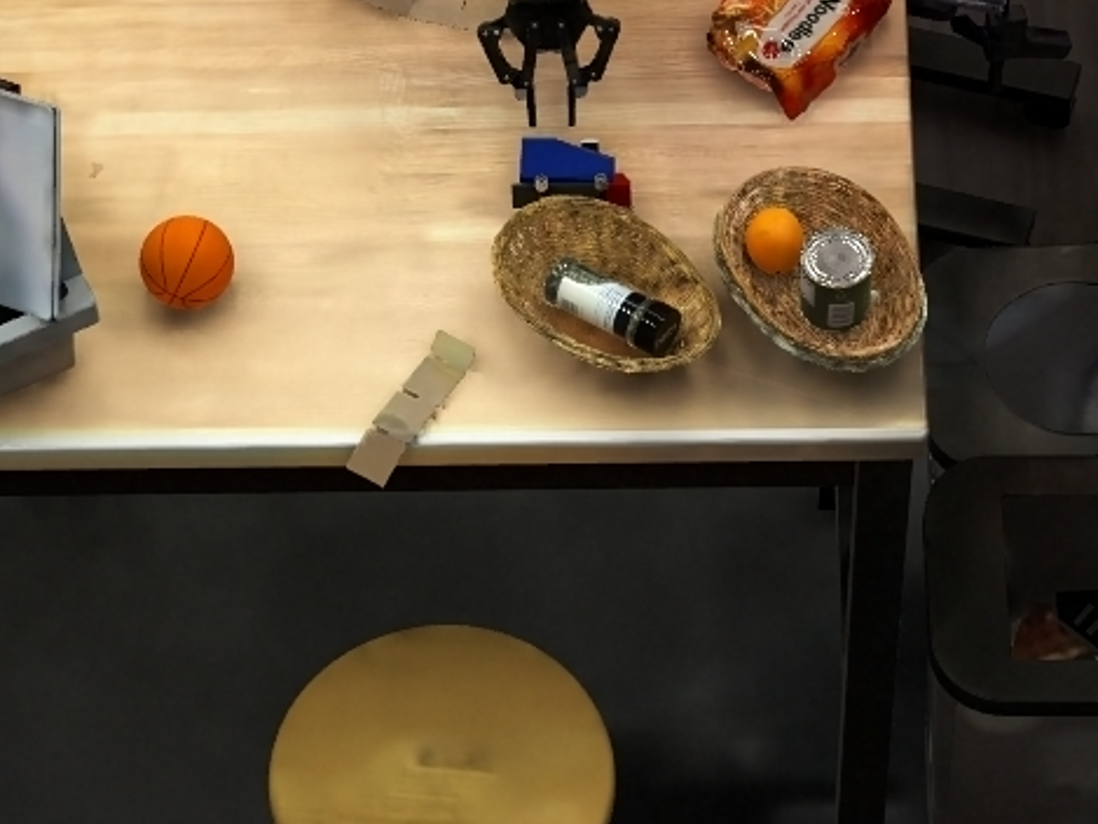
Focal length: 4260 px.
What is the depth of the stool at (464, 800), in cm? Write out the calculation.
True size ≈ 32.9 cm
Edge pixels: (269, 800), (613, 800)
Size in the image = 613 − 269 = 344 px
Distance = focal length × true size / size in the image = 4260 × 32.9 / 344 = 407.4 cm
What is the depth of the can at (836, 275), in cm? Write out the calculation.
True size ≈ 9.9 cm
Edge pixels: (834, 334), (839, 227)
Size in the image = √((839 − 834)² + (334 − 227)²) = 107 px
Distance = focal length × true size / size in the image = 4260 × 9.9 / 107 = 394.1 cm
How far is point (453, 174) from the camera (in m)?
4.08
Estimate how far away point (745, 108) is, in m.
4.10
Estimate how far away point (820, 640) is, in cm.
492.6
